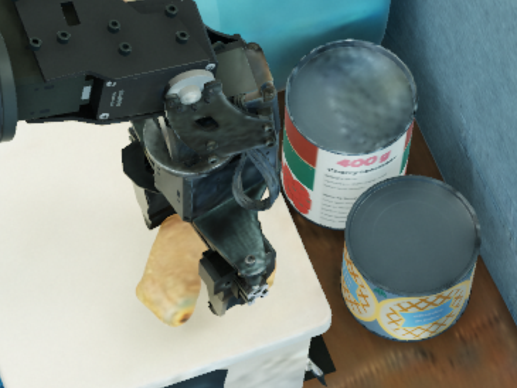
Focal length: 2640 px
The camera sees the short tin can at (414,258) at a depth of 1.3 m.
